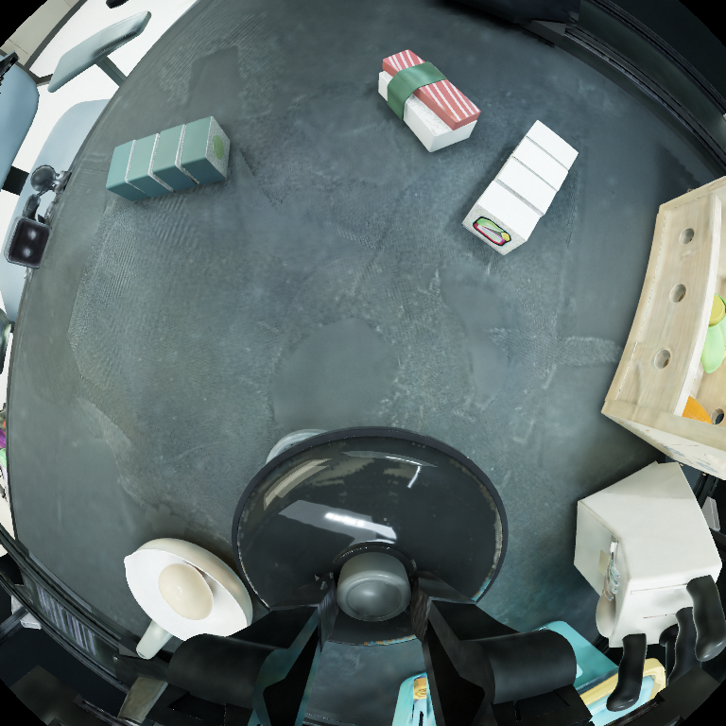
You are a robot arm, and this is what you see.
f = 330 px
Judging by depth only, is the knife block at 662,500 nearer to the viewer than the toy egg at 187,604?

yes

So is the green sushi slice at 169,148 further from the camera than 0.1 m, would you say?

yes

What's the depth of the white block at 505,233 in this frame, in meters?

0.173 m

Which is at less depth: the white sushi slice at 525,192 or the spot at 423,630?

the spot at 423,630

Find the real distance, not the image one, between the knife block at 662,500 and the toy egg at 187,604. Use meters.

0.361 m

